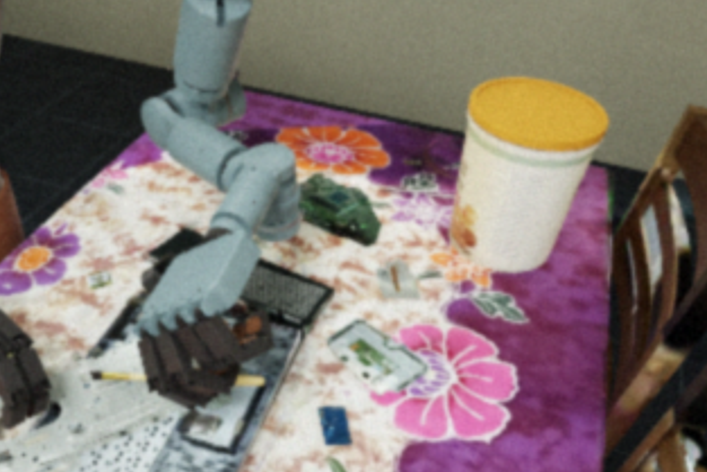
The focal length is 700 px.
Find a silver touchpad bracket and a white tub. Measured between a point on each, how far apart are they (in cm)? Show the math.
Silver touchpad bracket: pixel (389, 366), depth ≈ 85.8 cm
White tub: pixel (525, 179), depth ≈ 90.2 cm
Gap in the image plane ≈ 29.8 cm
Depth gap = 90.2 - 85.8 = 4.4 cm
Straight-line distance = √(gap in the image plane² + depth gap²) = √(29.8² + 4.4²) = 30.1 cm
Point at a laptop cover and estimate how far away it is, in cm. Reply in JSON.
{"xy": [224, 421], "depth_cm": 77.1}
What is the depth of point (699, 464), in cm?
65.5
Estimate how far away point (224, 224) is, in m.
0.718
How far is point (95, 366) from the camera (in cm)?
79.2
